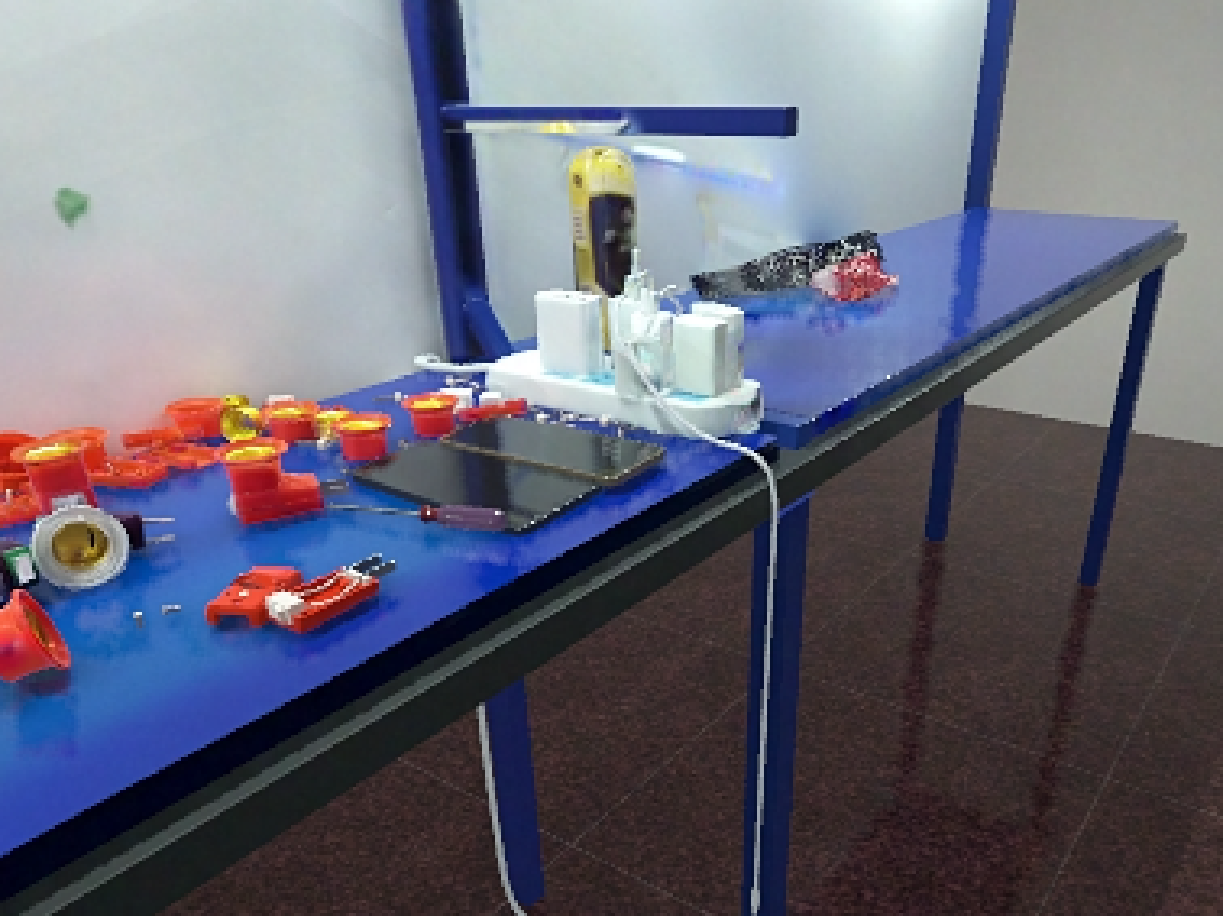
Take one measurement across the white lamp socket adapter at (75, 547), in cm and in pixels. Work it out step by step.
Actual size ≈ 6.3 cm
Opposite edges: (29, 547), (145, 547)
Apparent size = 145 - 29 = 116 px
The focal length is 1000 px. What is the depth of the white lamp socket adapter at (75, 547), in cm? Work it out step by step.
Depth = focal length * actual size / apparent size = 1000 * 6.3 / 116 = 54.3 cm
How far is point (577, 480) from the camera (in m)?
0.683
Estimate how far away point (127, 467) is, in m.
0.718
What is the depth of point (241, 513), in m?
0.630
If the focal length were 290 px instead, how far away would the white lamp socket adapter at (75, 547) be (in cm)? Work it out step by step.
Depth = focal length * actual size / apparent size = 290 * 6.3 / 116 = 15.8 cm
